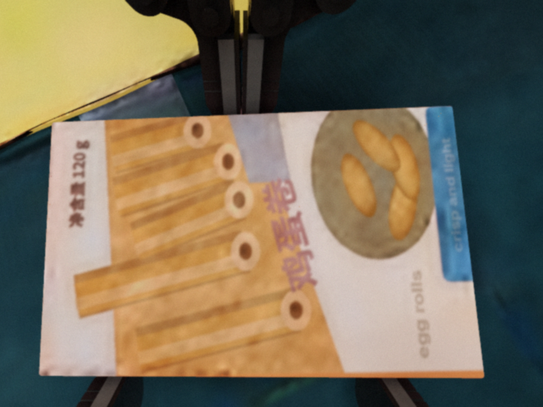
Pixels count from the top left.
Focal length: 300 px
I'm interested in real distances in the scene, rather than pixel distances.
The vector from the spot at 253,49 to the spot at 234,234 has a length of 6.1 cm.
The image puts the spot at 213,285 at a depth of 10.2 cm.
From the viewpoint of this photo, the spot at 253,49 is 9.6 cm away.
